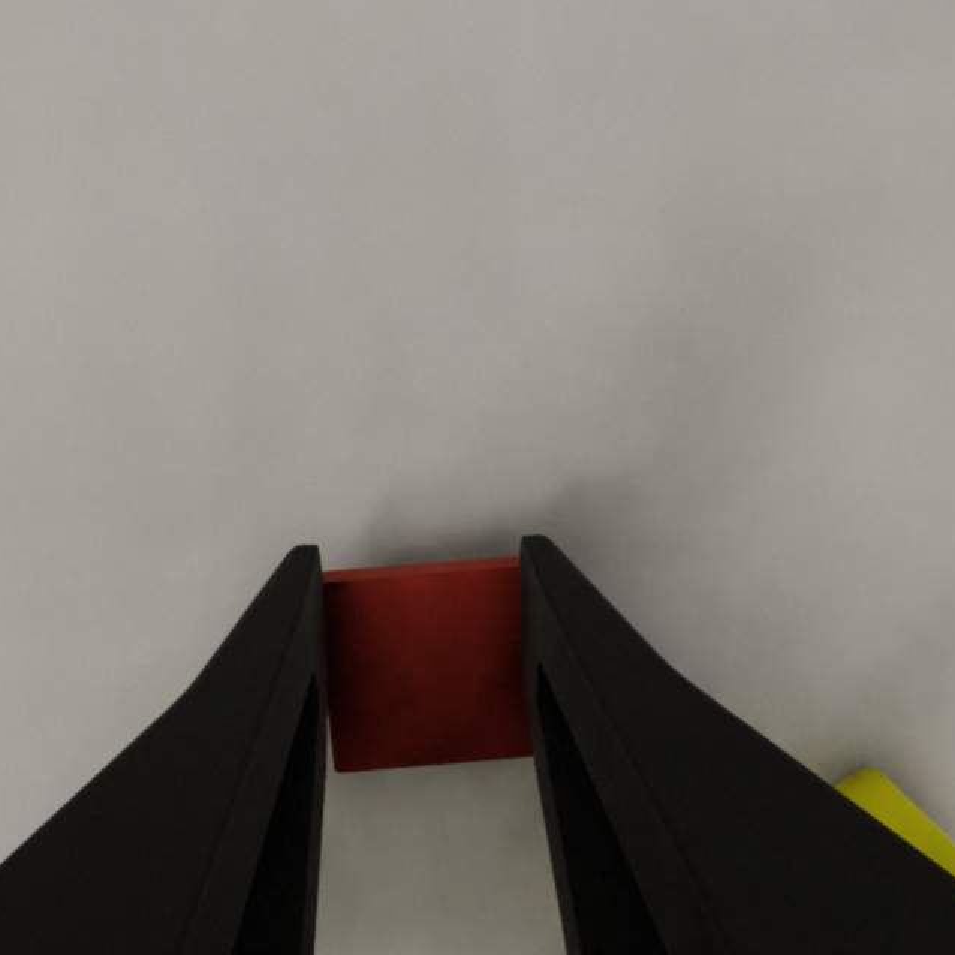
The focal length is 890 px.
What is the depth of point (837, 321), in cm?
14.0
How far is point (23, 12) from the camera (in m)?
0.123
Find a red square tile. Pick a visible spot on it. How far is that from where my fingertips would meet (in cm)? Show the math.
Where the fingertips would meet: at (421, 578), depth ≈ 11.0 cm
Red square tile: at (409, 689), depth ≈ 11.0 cm
Forward = object depth − fingertip depth = 11.0 − 11.0 = 0.0 cm
Right of the fingertips ≈ -0.1 cm
Down from the fingertips ≈ 1.4 cm
Distance = √(forward² + right² + down²) = √(0.0² + (-0.1)² + 1.4²) = 1.4 cm
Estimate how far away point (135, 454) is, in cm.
13.5
